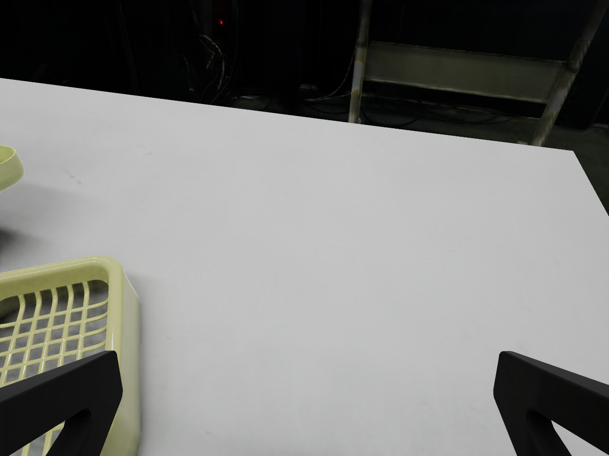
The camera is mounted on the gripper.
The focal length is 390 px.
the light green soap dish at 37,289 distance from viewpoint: 230 mm.
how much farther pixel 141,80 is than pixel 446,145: 1168 mm.
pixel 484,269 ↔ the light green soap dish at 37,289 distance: 293 mm.
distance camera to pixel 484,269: 280 mm.
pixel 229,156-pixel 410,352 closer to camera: Pixel 410,352.
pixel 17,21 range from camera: 1424 mm.
